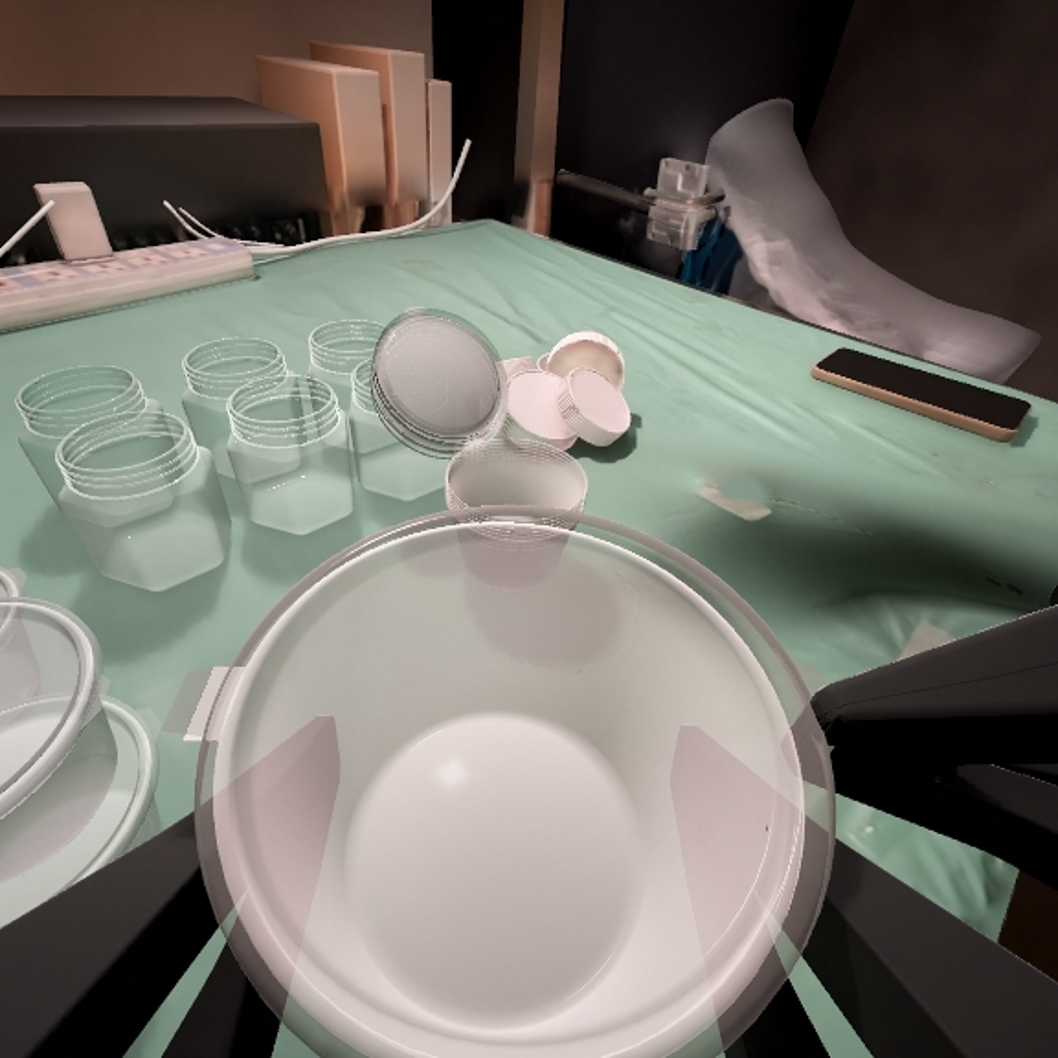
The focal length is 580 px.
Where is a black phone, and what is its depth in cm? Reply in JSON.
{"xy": [926, 388], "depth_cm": 49.3}
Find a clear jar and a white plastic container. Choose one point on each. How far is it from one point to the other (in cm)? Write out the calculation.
Clear jar: pixel (298, 456), depth: about 28.7 cm
White plastic container: pixel (382, 871), depth: about 5.9 cm
Offset across the image: about 11.5 cm
Depth offset = 28.7 - 5.9 = 22.8 cm
Distance = sqrt(offset across the image^2 + depth offset^2) = sqrt(11.5^2 + 22.8^2) = 25.5 cm
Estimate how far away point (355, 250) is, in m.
0.722
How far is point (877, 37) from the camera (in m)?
1.365
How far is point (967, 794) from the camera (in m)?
0.070
